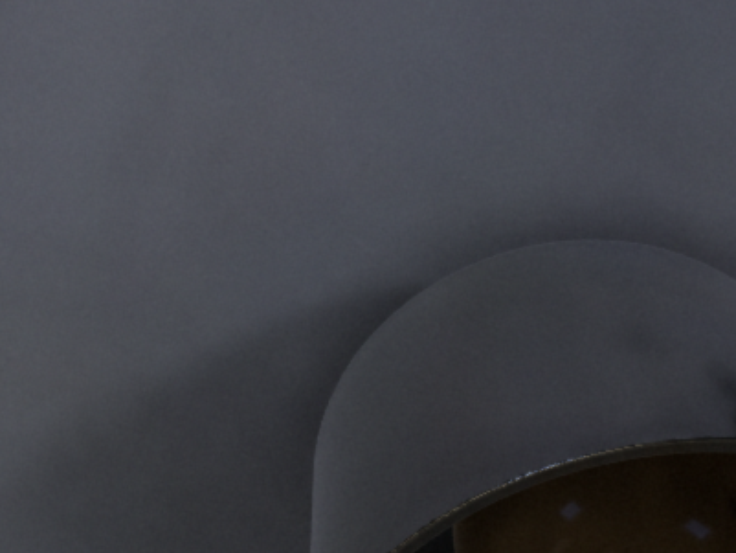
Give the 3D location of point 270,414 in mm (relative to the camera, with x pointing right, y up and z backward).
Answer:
(-19, -26, -205)

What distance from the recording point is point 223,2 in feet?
0.58

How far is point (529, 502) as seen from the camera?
0.500 feet

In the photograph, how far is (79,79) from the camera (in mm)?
181

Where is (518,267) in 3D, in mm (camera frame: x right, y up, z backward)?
(23, 1, -165)

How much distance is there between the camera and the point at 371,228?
0.628ft

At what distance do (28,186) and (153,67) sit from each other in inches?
1.21

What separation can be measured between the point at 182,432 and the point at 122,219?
0.04 meters

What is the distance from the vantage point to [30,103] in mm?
182

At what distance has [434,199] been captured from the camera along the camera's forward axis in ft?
0.62

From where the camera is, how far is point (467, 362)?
145mm

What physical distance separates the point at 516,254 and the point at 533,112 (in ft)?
0.09

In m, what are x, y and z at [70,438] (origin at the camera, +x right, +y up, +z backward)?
(-0.058, -0.031, -0.206)

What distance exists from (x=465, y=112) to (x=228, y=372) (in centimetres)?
6.5

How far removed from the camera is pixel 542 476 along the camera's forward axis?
0.11 m

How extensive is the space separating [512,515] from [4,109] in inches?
4.20

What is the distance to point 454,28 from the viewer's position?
0.18m
